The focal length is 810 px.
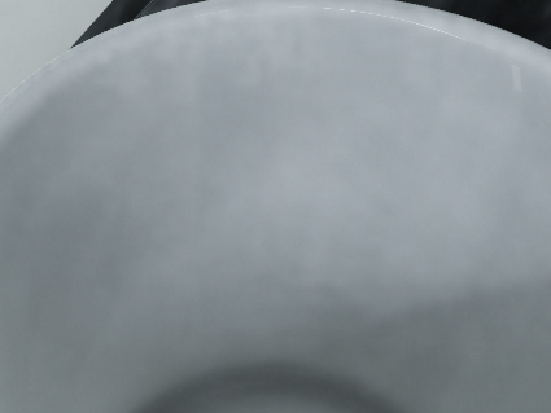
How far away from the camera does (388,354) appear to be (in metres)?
0.150

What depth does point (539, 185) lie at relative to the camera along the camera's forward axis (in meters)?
0.107

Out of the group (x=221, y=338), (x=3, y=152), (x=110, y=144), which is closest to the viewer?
(x=3, y=152)

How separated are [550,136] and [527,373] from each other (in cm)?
3.9

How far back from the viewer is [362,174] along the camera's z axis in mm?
124

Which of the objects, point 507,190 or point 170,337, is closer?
point 507,190

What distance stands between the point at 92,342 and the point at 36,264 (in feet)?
0.098

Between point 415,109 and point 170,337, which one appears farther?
point 170,337

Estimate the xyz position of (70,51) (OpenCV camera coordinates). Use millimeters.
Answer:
(-24, -18, 93)

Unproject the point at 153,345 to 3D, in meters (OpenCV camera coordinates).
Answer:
(-0.022, 0.025, 0.143)

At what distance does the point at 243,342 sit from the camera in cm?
15.6

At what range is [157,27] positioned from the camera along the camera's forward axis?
0.098 meters

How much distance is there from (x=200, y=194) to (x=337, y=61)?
30mm

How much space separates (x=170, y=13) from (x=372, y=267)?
59 mm

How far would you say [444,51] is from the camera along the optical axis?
0.105 meters

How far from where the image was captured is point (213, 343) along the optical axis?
0.154 meters

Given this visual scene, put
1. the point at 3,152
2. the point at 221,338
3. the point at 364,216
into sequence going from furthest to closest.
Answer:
the point at 221,338 → the point at 364,216 → the point at 3,152

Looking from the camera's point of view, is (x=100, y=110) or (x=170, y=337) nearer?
(x=100, y=110)

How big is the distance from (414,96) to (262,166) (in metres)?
0.025

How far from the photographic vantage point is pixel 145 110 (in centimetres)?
10.5

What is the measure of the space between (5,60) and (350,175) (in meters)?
0.143

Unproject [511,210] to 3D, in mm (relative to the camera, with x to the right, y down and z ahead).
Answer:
(32, 1, 113)

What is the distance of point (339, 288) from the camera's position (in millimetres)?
144
